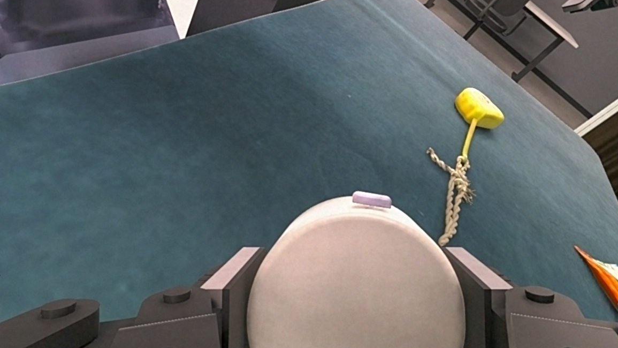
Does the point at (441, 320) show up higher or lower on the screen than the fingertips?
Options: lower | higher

lower

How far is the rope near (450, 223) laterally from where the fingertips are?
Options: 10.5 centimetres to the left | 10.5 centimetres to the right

10.5 centimetres to the right

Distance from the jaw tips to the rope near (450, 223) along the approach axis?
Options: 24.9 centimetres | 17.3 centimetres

24.9 centimetres

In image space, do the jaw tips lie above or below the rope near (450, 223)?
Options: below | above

below

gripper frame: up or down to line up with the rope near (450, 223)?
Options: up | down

down

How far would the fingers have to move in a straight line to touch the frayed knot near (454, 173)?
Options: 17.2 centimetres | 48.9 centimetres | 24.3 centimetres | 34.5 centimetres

34.5 centimetres

